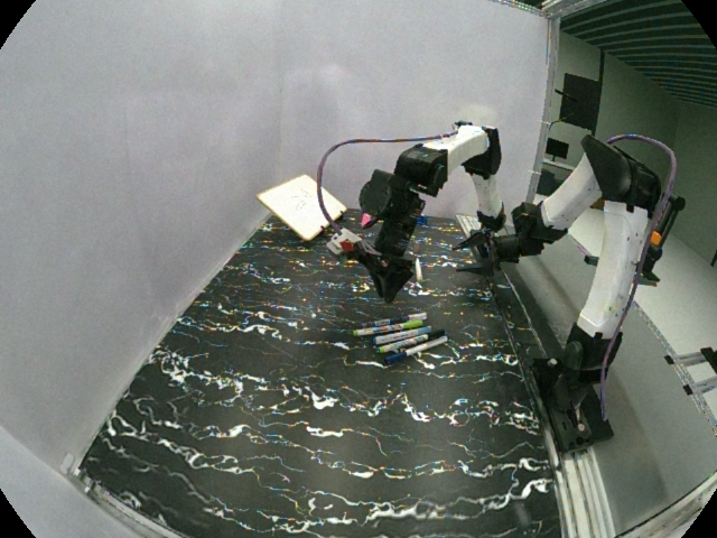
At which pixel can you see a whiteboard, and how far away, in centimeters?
(283, 198), 86.4 centimeters

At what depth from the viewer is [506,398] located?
41.5cm

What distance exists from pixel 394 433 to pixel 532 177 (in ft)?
3.72

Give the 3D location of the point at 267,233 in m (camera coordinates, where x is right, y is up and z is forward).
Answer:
(-0.295, 0.114, 0.900)

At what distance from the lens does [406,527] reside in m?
0.25

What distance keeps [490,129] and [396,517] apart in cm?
69.7

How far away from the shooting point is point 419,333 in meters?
0.55

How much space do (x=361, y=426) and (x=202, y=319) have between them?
0.39 m

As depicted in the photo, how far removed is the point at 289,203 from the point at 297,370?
0.56 m

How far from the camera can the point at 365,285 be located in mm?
685

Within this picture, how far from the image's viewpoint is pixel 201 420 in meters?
0.35

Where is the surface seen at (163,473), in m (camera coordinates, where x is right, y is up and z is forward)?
(-0.270, -0.282, 0.264)

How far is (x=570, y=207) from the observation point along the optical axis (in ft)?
1.34

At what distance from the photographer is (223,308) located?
0.58m

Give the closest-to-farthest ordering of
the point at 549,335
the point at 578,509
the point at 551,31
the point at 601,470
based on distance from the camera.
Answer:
the point at 578,509
the point at 601,470
the point at 549,335
the point at 551,31

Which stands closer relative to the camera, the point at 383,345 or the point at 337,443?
the point at 337,443

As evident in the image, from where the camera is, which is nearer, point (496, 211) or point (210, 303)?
point (210, 303)

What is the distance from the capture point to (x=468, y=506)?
0.27 meters
